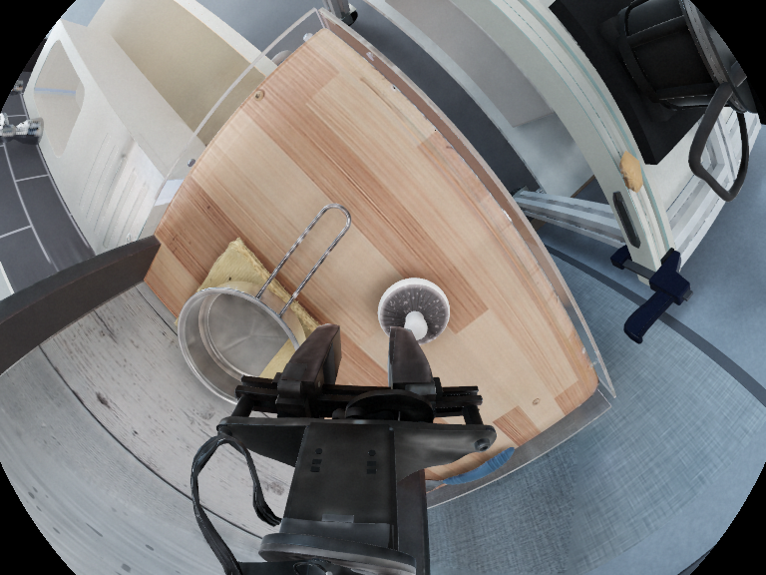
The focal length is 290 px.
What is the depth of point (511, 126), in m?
0.435
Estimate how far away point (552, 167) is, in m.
0.457
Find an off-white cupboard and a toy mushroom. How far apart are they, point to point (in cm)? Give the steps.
Off-white cupboard: pixel (225, 33), depth ≈ 18.2 cm
Toy mushroom: pixel (431, 319), depth ≈ 17.6 cm
Difference in the image plane ≈ 33.6 cm
Depth difference = 18.2 - 17.6 = 0.6 cm
Distance = √(difference in the image plane² + depth difference²) = √(33.6² + 0.6²) = 33.6 cm
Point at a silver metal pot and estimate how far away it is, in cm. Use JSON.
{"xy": [242, 343], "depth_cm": 20.3}
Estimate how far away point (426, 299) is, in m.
0.172
